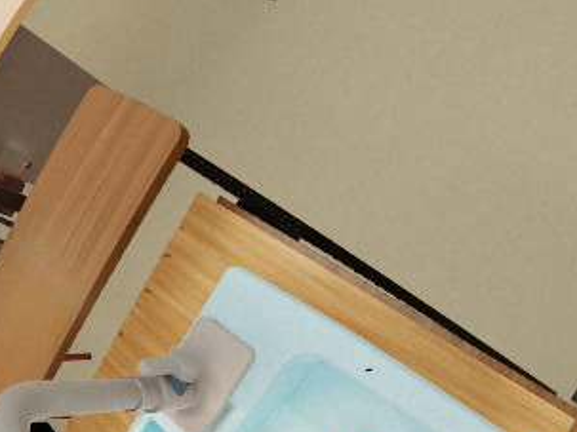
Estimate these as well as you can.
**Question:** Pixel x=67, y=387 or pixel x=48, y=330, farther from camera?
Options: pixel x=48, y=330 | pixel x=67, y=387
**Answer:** pixel x=48, y=330

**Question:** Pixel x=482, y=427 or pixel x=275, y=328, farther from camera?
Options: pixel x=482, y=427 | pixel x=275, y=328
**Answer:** pixel x=275, y=328

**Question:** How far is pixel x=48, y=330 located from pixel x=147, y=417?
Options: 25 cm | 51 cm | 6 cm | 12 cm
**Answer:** 12 cm

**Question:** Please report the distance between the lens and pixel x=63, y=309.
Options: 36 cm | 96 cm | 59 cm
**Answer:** 36 cm

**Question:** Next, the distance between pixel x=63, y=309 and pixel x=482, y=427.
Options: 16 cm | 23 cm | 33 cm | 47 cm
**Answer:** 33 cm

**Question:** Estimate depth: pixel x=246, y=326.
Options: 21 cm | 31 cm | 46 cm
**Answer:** 31 cm

